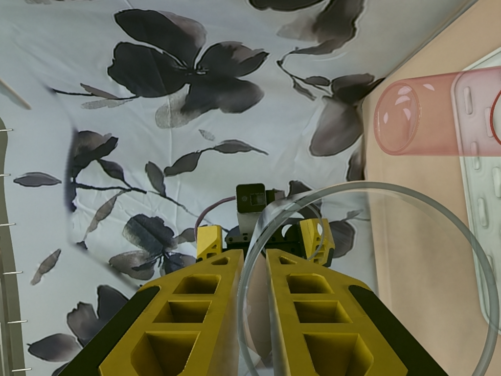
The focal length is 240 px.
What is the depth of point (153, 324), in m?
0.051
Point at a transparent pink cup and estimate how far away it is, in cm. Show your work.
Location: (452, 124)
Edges: (437, 74), (437, 156)
Size in pixels = 156 - 74 = 82 px
Real size ≈ 6.6 cm
Depth = focal length · real size / size in pixels = 240 · 6.6 / 82 = 19.3 cm
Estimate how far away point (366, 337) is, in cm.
4.6
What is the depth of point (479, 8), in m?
0.270
